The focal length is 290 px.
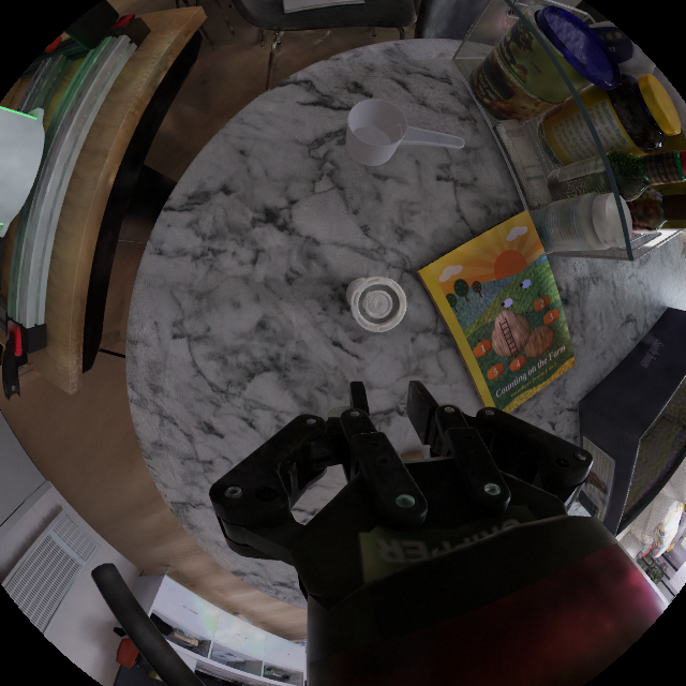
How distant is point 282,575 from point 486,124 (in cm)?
66.3

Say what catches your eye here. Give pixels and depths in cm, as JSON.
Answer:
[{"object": "clear container", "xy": [549, 114], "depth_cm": 13.5}, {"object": "chair", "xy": [394, 20], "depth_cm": 36.7}, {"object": "measuring cup", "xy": [376, 121], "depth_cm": 20.4}]

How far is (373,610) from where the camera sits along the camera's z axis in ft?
0.095

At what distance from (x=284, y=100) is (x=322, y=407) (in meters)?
0.307

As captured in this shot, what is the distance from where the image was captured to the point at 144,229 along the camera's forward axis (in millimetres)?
402

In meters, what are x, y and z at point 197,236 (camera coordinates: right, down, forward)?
(-0.135, -0.099, 0.232)

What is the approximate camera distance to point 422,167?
227 millimetres

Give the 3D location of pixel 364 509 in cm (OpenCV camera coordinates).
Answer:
(0.6, 4.5, 7.0)

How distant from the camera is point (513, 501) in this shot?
66 mm

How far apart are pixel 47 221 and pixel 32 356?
0.733 feet

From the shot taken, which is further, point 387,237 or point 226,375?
point 226,375

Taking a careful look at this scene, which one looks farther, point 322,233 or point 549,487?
point 322,233

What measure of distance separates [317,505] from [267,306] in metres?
0.240

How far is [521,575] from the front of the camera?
0.96 inches

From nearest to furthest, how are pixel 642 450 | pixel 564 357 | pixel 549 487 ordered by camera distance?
1. pixel 549 487
2. pixel 564 357
3. pixel 642 450

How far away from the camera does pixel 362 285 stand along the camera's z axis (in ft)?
0.548

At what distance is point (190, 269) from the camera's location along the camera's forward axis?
23.9cm

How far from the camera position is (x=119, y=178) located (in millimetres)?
266
